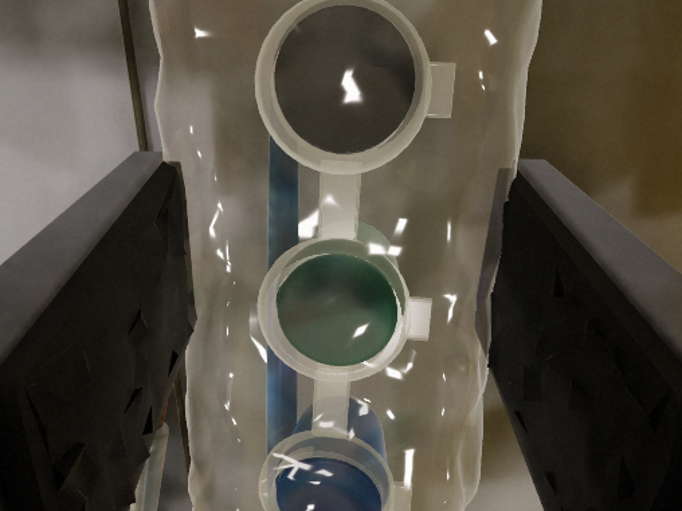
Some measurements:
For this image, is the thin rod at (x=122, y=10) less than 0.04 meters away from the camera?
Answer: no
Tell me the distance between the camera and the spot at pixel (x=595, y=474).
Answer: The spot at pixel (x=595, y=474) sits about 0.046 meters away.
How much distance separates the camera from the spot at pixel (x=525, y=227)?
Answer: I'd estimate 0.063 meters.
From the camera, how far is the spot at pixel (x=149, y=201)?
Answer: Around 0.061 meters.
What's the depth to the spot at pixel (x=134, y=188)?
Answer: About 0.063 meters.
What's the as-the-crow-flies distance from the spot at pixel (x=537, y=449) to the thin rod at (x=122, y=10)?
Answer: approx 0.086 meters
Estimate the real-world distance between the spot at pixel (x=610, y=390) and the spot at pixel (x=149, y=201).
Answer: That's roughly 0.046 meters.
How far is the spot at pixel (x=595, y=474) from the spot at pixel (x=134, y=188)?
Answer: 0.050 meters
